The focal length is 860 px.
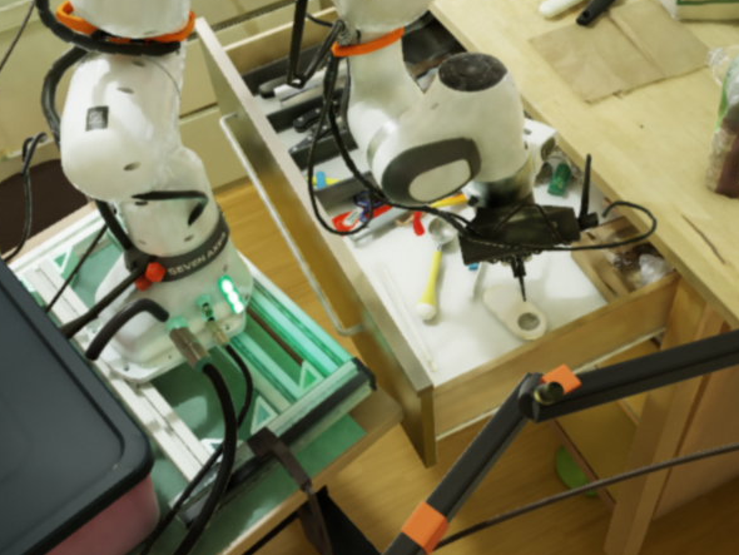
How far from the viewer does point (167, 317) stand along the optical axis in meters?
1.009

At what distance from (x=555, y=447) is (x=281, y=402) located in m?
0.948

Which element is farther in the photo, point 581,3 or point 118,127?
point 581,3

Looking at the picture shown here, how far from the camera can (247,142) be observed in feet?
4.596

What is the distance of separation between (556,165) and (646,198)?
1.072ft

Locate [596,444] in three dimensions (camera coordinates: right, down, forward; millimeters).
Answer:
(407, 298, 1545)

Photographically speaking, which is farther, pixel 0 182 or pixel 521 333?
pixel 0 182

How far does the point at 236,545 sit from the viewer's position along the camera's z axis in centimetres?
97.3

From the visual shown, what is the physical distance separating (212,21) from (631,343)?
129.6cm

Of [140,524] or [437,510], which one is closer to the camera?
[437,510]

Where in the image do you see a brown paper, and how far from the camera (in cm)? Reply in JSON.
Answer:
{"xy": [613, 64], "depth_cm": 119.4}

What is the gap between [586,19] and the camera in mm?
1245

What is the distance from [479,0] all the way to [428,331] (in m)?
0.527

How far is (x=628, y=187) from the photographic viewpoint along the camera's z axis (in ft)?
3.451

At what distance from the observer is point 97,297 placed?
42.18 inches

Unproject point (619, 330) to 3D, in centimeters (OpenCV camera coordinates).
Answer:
(31.9, 6.7, 110.1)

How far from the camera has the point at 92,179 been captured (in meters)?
0.801

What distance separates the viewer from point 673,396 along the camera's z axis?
1.169 meters
